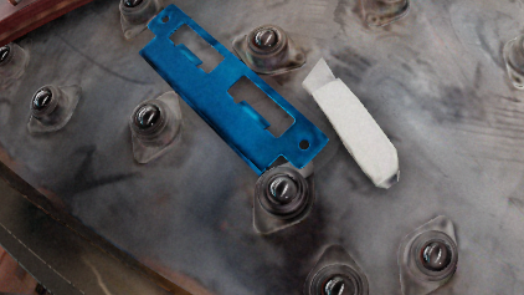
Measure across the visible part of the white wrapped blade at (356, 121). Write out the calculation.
Physical size ~ 2.1 cm
Edges: (338, 135), (368, 113)
Size in the image = sqrt((368 - 338)**2 + (135 - 113)**2) = 37 px
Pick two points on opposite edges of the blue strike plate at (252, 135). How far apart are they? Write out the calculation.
Physical size ~ 4.0 cm
Edges: (205, 120), (250, 68)
Size in the image = sqrt((250 - 205)**2 + (120 - 68)**2) = 69 px
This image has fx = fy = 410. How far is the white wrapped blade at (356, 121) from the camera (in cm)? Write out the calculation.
Depth = focal length * physical size / size in the image = 410 * 2.1 / 37 = 23.3 cm
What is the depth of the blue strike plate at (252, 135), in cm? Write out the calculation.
Depth = focal length * physical size / size in the image = 410 * 4.0 / 69 = 23.8 cm
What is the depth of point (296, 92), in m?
0.230
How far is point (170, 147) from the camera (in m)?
0.222
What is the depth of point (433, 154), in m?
0.212
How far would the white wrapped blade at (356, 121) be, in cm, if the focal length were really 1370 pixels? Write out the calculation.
Depth = focal length * physical size / size in the image = 1370 * 2.1 / 37 = 77.8 cm
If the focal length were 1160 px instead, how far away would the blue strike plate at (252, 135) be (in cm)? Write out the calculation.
Depth = focal length * physical size / size in the image = 1160 * 4.0 / 69 = 67.2 cm
